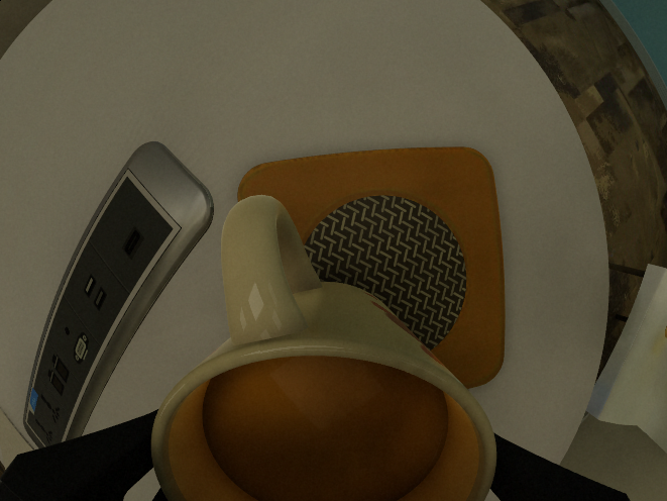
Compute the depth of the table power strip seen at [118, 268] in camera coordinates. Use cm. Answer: 16.2 cm
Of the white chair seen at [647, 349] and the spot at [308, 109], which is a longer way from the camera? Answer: the white chair seen at [647, 349]
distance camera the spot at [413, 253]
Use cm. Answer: 16.2 cm
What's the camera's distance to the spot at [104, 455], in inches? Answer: 1.5 in
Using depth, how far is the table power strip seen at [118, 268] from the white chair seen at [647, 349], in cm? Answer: 109.4 cm
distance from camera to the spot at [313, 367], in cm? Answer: 7.5 cm
